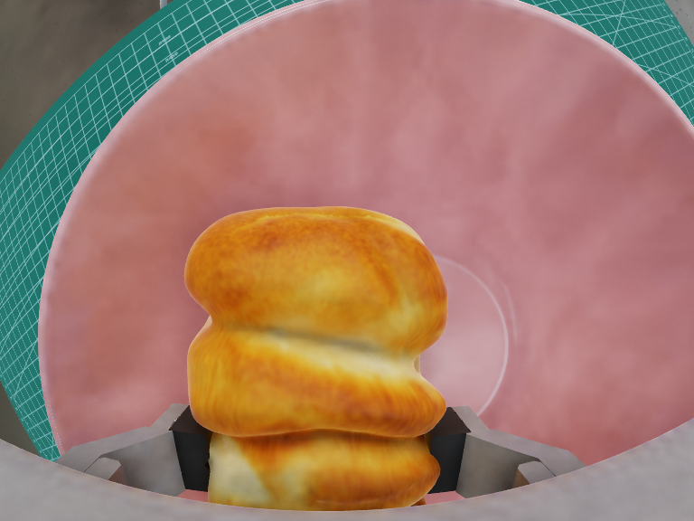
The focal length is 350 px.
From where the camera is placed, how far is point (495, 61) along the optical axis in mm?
67

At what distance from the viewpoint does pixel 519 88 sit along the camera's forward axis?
2.87 inches

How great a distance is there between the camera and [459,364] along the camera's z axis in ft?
0.47

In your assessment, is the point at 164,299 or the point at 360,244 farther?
the point at 164,299

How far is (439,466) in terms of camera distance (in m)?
0.07

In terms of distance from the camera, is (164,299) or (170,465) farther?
(164,299)

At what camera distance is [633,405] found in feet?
0.30

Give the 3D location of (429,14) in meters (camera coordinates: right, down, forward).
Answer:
(0.017, -0.050, 0.057)

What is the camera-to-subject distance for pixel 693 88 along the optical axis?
5.07 inches

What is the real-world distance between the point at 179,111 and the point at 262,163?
0.03 metres

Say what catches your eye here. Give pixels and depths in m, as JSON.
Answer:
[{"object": "golden brown bread", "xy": [274, 299], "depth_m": 0.060}]

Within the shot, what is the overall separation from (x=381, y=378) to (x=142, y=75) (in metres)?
0.19

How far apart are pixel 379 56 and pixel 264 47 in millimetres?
26

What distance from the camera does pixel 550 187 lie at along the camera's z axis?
10.0 centimetres

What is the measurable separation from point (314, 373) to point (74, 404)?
7.3 centimetres

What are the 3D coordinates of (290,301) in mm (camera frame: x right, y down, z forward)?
(-10, 7, 61)

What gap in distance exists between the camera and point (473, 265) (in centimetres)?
13.8

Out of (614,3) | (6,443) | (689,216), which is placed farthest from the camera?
(614,3)
